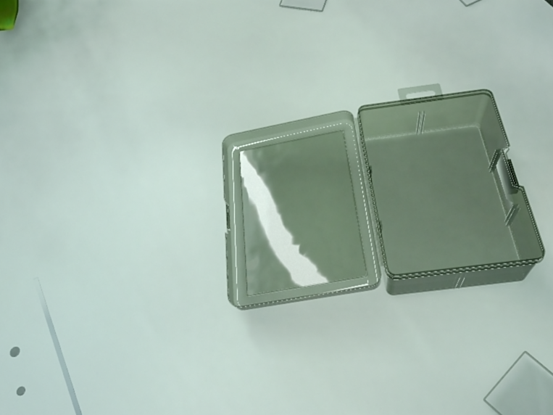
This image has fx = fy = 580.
[INFO] the clear grey plastic box located at (308, 195) distance to camera (metres): 0.483
[INFO] range to the point at (393, 361) (metres): 0.435
[INFO] greater camera distance (the point at (406, 78), the point at (114, 294)): point at (406, 78)
[INFO] the point at (101, 162) depth (metres): 0.557
